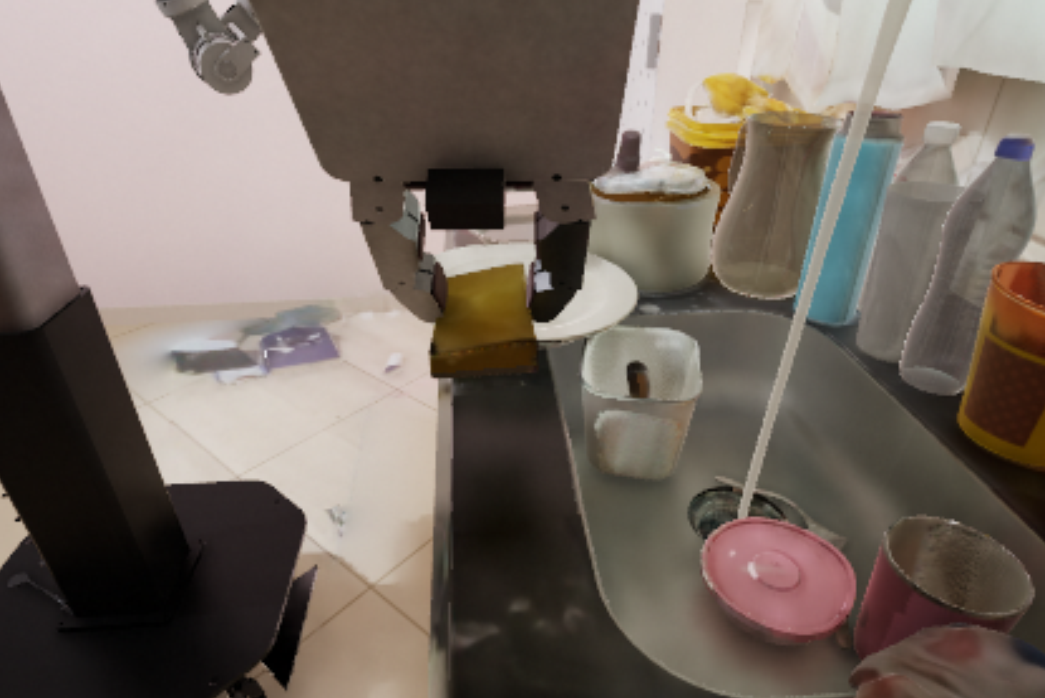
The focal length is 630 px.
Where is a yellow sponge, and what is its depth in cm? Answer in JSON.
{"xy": [469, 323], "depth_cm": 47.0}
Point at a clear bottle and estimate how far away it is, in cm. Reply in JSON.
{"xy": [950, 306], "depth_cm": 54.2}
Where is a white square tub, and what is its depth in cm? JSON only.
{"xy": [635, 434], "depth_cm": 59.0}
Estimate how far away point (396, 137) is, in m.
0.313
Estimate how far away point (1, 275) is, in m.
0.732
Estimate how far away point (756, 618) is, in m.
0.458
